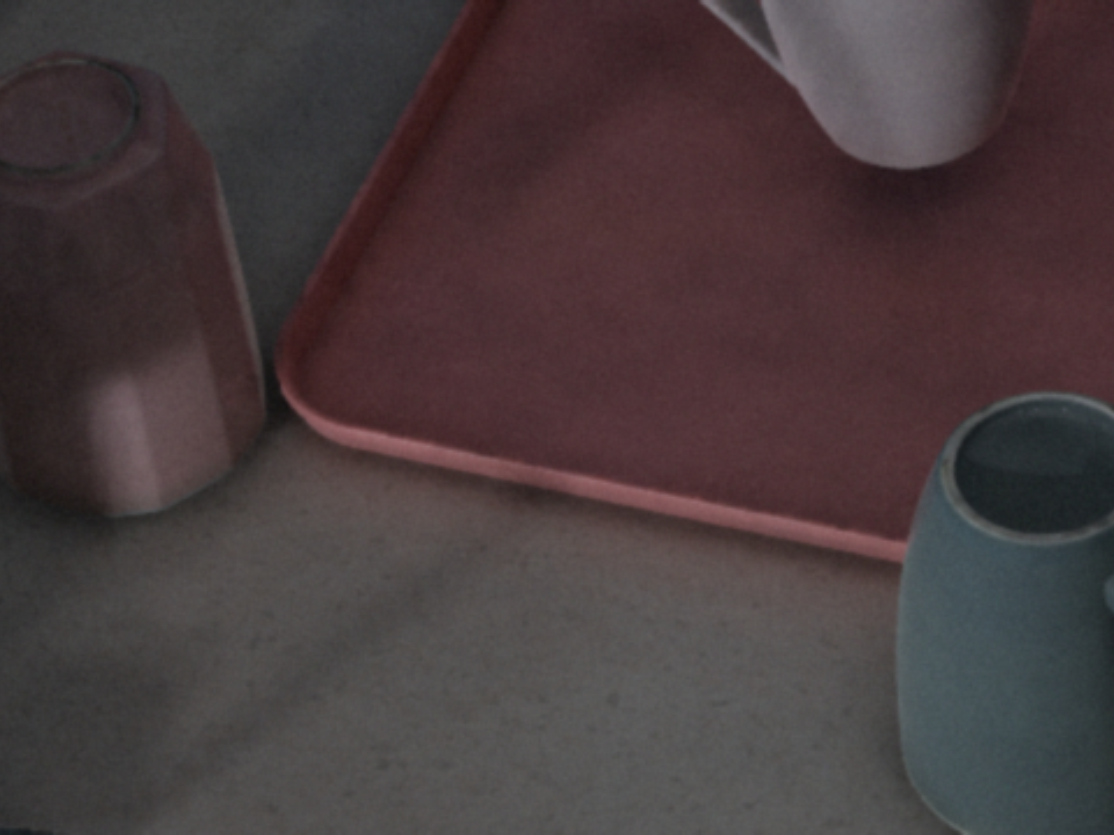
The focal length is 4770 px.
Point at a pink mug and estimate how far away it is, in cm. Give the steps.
Pixel: (121, 172)
Opposite edges: (41, 55), (147, 512)
Size in pixels = √((147 − 41)² + (512 − 55)²) = 469 px
Physical size ≈ 13.0 cm
Depth = focal length × physical size / size in pixels = 4770 × 13.0 / 469 = 132.2 cm
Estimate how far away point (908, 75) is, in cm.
128.6
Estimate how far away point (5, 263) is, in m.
1.258
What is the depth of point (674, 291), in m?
1.355
